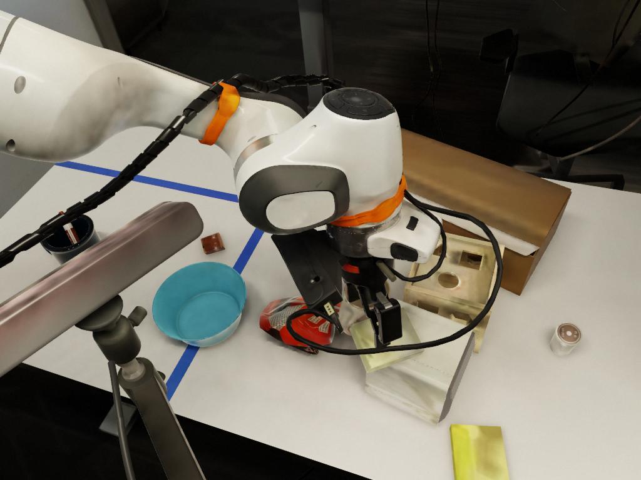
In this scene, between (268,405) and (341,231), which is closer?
(341,231)

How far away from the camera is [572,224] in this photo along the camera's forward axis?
42.93 inches

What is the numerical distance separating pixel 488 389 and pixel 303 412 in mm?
313

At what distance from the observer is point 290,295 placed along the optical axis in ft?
3.344

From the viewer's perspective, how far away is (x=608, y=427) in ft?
2.653

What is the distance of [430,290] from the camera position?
83.4cm

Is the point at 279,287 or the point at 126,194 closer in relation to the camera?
the point at 279,287

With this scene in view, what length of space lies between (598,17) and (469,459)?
155.7 centimetres

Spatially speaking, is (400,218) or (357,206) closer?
(357,206)

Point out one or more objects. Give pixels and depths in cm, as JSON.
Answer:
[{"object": "wooden shape sorter", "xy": [477, 280], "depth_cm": 84.8}, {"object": "small cylinder", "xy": [569, 335], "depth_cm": 86.8}, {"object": "blue bowl", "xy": [189, 303], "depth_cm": 101.9}]

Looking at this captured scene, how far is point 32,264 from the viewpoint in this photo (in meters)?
1.122

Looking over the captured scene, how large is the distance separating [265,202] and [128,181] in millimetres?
140

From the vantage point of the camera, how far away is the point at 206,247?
1102mm

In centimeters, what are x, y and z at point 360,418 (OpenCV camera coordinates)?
(6.5, 29.4, 84.6)

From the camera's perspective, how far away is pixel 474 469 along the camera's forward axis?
2.525 feet

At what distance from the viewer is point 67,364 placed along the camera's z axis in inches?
37.44

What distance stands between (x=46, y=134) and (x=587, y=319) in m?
0.911

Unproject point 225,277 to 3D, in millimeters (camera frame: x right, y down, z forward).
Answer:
(-185, 73, 1004)
